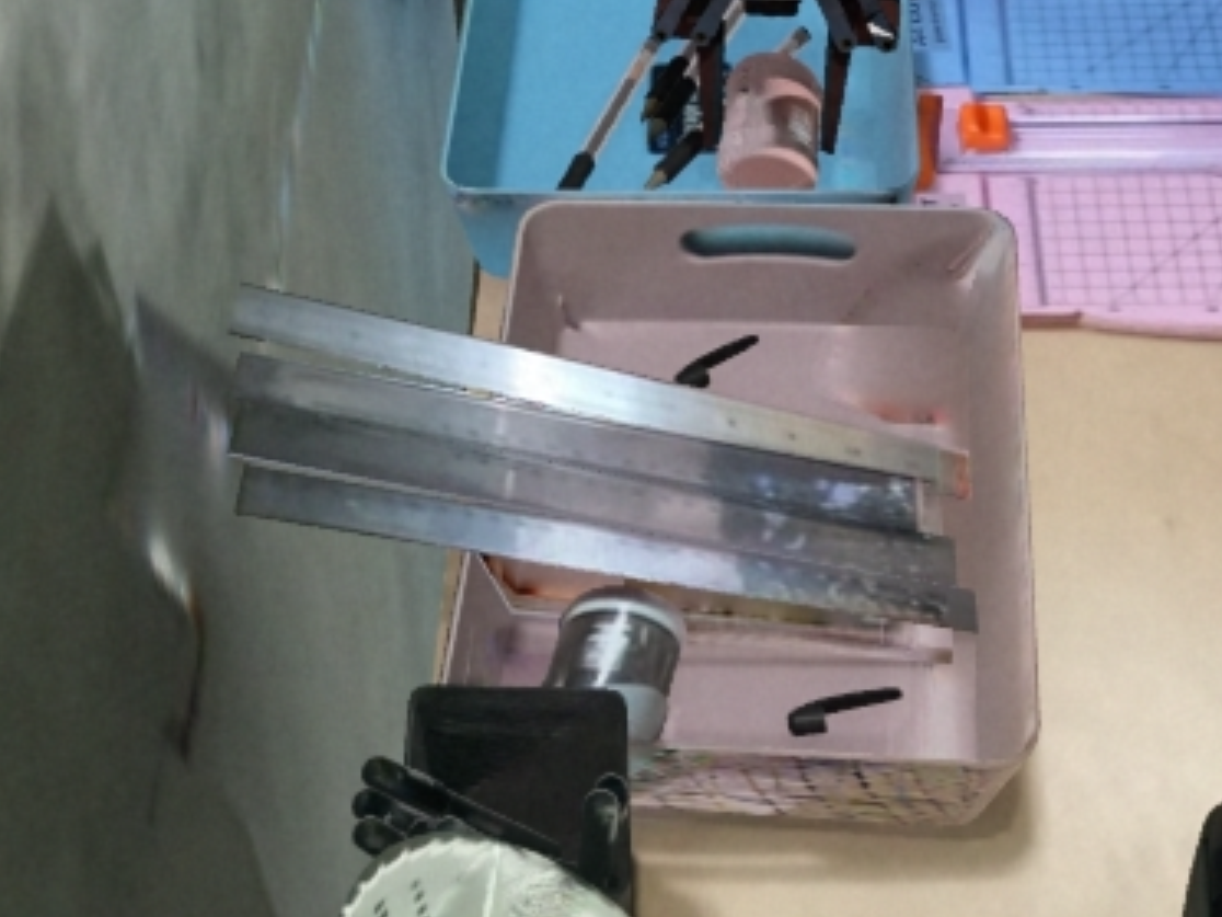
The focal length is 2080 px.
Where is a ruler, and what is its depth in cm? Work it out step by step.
Pixel: (642, 445)
Opposite edges: (233, 378), (939, 508)
Size in the image = √((939 - 233)² + (508 - 378)²) = 718 px
True size ≈ 30.5 cm
Depth = focal length · true size / size in the image = 2080 · 30.5 / 718 = 88.4 cm
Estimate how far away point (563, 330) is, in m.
0.99
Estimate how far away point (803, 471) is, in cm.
88.9
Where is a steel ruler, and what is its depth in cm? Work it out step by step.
Pixel: (415, 350)
Opposite edges: (233, 307), (968, 478)
Size in the image = √((968 - 233)² + (478 - 307)²) = 755 px
True size ≈ 32.8 cm
Depth = focal length · true size / size in the image = 2080 · 32.8 / 755 = 90.4 cm
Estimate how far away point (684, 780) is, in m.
0.80
